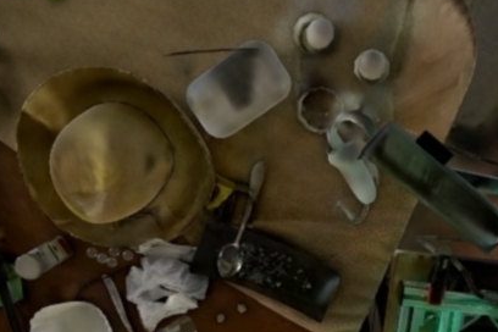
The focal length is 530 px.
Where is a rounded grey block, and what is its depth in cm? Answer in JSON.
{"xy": [255, 86], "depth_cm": 81.2}
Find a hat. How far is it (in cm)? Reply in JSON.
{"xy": [122, 186], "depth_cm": 80.6}
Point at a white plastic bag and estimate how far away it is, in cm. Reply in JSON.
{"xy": [165, 271], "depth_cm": 95.4}
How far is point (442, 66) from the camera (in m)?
0.881
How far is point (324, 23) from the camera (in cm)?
76.8
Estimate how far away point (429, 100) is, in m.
0.895
